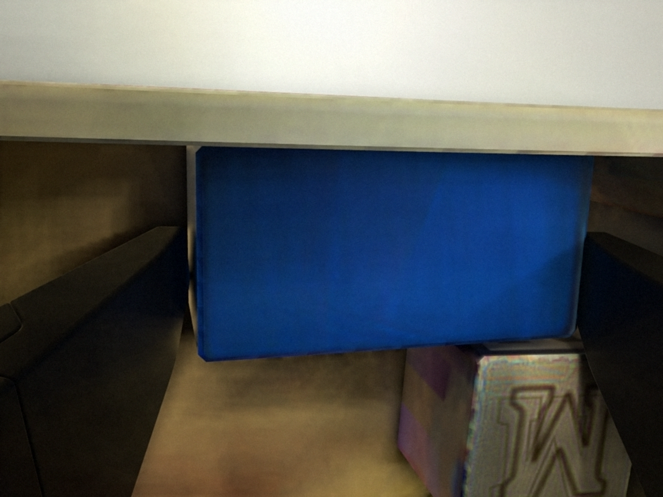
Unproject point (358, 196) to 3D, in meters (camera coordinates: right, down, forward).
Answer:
(0.004, -0.007, 0.096)

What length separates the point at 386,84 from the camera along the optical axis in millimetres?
126

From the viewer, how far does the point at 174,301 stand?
0.335 ft

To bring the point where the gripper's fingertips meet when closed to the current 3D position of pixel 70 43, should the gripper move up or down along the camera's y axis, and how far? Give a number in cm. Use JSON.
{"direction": "up", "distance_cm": 3.5}

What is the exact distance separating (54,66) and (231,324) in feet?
0.17

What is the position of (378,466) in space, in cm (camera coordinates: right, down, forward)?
(0.9, 4.2, 13.7)

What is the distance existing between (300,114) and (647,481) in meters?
0.07

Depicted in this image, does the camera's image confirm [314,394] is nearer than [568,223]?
No

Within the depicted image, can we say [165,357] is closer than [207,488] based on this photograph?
Yes

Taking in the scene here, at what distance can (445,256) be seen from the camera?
0.10m

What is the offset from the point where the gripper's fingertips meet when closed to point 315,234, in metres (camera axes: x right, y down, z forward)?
(-0.008, -0.004, -0.017)

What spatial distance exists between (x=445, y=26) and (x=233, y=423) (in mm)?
81

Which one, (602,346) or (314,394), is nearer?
(602,346)

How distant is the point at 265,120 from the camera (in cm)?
6.1

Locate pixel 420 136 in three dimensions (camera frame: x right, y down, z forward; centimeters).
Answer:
(0.8, -1.0, 6.4)

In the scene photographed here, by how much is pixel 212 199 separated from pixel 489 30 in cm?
6.7

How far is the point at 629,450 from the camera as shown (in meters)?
0.09

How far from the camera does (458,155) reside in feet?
0.32

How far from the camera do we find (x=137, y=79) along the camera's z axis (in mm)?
116

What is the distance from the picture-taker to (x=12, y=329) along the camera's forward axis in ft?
0.23

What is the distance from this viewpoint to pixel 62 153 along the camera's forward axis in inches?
4.38

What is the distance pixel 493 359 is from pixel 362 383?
34mm

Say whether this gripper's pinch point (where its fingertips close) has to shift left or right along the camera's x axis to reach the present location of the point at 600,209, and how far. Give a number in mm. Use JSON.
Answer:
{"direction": "right", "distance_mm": 43}

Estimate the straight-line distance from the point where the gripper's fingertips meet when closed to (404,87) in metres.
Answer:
0.04

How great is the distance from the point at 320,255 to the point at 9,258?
52mm
